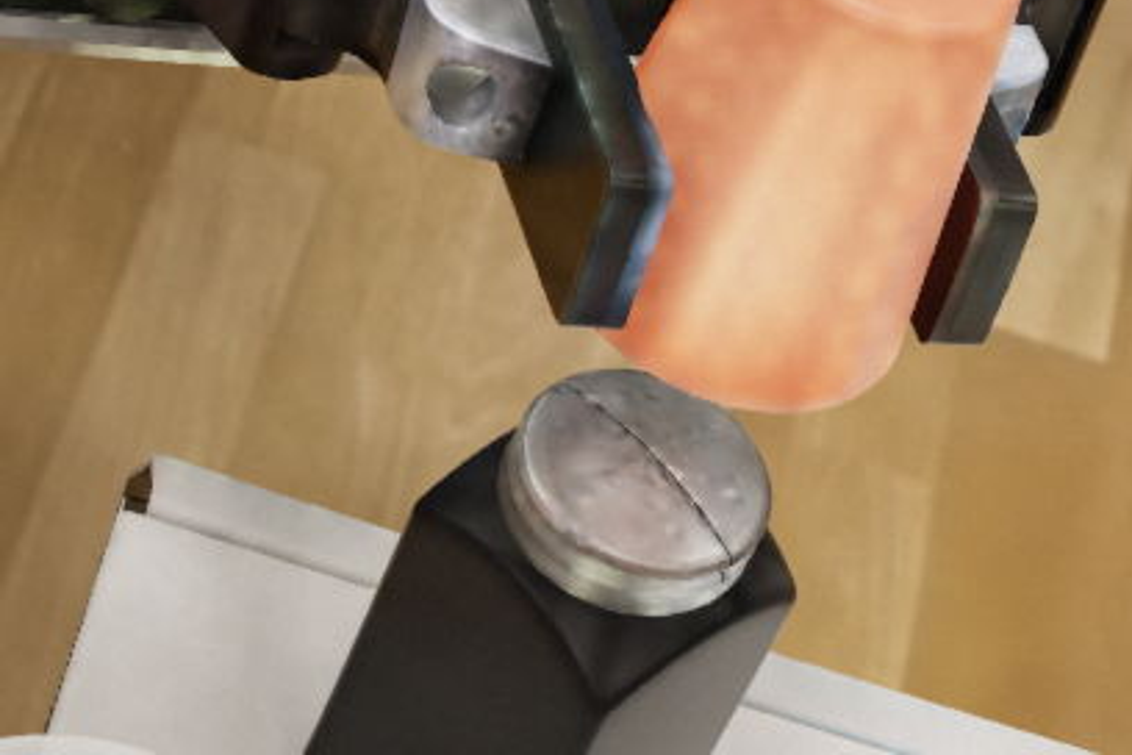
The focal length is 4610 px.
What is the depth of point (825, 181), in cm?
47.3
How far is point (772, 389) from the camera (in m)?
0.49
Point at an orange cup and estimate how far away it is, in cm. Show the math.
Position in the image: (805, 290)
Opposite edges: (635, 63), (959, 178)
Size in pixels = sqrt((959 - 635)**2 + (178 - 63)**2) = 344 px
Real size ~ 3.6 cm
Distance from the camera = focal length * real size / size in pixels = 4610 * 3.6 / 344 = 48.2 cm
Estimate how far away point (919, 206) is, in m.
0.48
